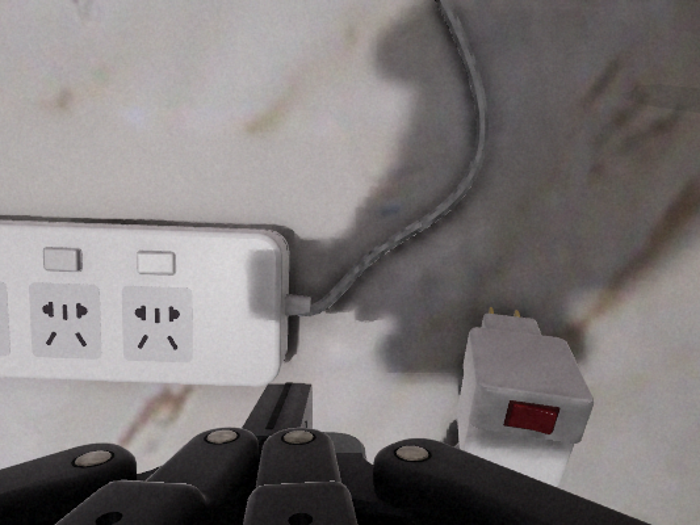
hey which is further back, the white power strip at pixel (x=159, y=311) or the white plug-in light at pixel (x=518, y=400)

Out of the white power strip at pixel (x=159, y=311) and the white plug-in light at pixel (x=518, y=400), the one further from the camera is the white power strip.

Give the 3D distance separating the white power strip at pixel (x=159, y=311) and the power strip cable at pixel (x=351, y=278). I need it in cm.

The distance from the white power strip at pixel (x=159, y=311) to the power strip cable at pixel (x=351, y=278) is 9.1 cm.

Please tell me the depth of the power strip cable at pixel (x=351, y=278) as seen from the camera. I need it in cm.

The power strip cable at pixel (x=351, y=278) appears at a camera distance of 22.6 cm.

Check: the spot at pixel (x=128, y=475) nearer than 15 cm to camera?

yes

